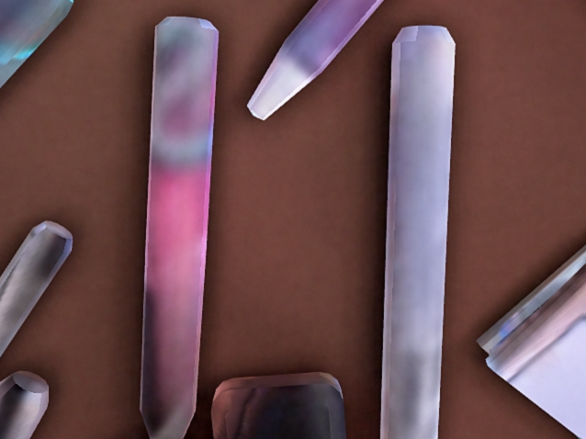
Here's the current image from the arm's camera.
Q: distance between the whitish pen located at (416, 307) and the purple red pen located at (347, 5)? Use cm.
Close to 5.4 centimetres.

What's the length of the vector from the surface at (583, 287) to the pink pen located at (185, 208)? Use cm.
Estimated: 7.4 centimetres.

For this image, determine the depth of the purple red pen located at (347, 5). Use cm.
It's about 11.7 centimetres away.

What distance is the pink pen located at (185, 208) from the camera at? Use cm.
That's 12.0 centimetres.

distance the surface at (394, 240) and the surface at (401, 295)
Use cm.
I get 1.0 centimetres.

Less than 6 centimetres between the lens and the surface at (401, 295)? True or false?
False

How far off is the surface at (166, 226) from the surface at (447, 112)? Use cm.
Best guess: 5.3 centimetres.

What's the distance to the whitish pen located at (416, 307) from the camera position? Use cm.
Approximately 12.3 centimetres.

